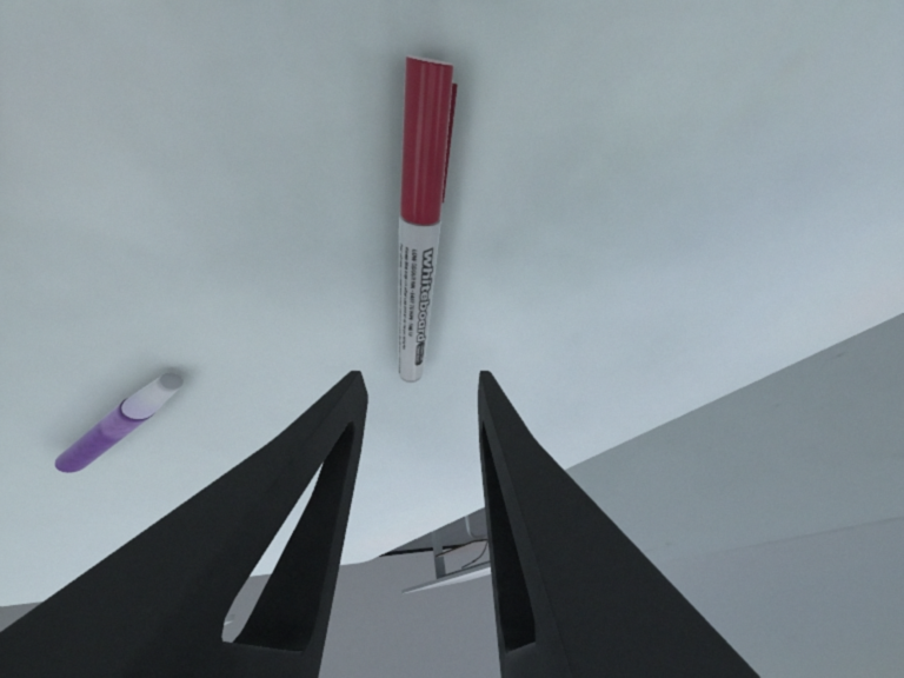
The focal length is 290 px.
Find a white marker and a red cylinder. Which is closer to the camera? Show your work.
White marker: pixel (411, 286), depth ≈ 12.8 cm
Red cylinder: pixel (430, 85), depth ≈ 8.0 cm
Depths: 8.0 < 12.8
Answer: red cylinder
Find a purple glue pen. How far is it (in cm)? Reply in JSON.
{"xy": [104, 429], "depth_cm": 16.5}
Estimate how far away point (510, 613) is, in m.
0.066
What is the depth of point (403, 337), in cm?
15.3
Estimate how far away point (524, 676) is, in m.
0.046
